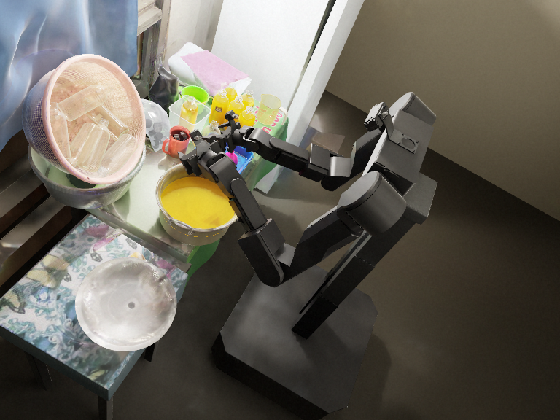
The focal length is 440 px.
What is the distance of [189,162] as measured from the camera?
4.113ft

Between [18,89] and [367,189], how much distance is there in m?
0.923

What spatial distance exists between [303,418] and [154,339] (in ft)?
3.383

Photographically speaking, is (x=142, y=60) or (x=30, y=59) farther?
(x=142, y=60)

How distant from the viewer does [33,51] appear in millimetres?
1171

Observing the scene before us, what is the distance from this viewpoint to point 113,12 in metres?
1.384

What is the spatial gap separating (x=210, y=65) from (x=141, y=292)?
3.424ft

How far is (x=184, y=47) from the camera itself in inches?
74.86

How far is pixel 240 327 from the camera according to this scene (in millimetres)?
1873

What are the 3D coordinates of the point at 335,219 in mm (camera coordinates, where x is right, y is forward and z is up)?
(137, 1100, -23)

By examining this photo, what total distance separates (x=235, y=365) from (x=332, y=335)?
446 mm

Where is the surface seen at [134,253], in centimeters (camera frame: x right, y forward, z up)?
(-44.0, 134.0, -13.1)

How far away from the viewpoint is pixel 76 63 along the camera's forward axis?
1246 millimetres

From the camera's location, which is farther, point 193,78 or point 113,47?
point 193,78

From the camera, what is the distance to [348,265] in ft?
4.845

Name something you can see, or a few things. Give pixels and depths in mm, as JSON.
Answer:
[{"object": "pink cloth", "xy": [227, 74], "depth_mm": 1876}, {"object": "metal pot lid", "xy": [117, 305], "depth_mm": 1226}, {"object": "clear empty plastic bottle", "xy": [114, 160], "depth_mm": 1308}]

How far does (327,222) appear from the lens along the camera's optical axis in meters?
1.117

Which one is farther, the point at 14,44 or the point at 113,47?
the point at 113,47
